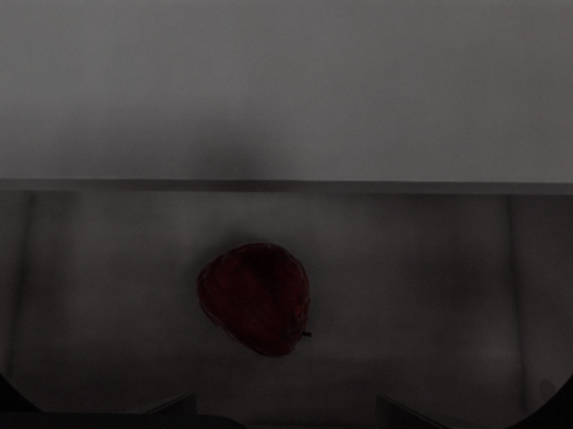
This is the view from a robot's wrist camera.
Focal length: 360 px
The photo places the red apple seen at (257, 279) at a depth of 19.8 centimetres.
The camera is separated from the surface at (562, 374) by 22.2 centimetres.
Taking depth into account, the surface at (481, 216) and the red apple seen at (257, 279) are 18.3 centimetres apart.
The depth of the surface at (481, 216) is 27.4 centimetres.
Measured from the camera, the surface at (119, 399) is 24.2 centimetres away.
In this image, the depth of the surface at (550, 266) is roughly 23.4 centimetres.
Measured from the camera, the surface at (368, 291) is 26.2 centimetres away.
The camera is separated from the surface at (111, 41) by 10.4 centimetres.
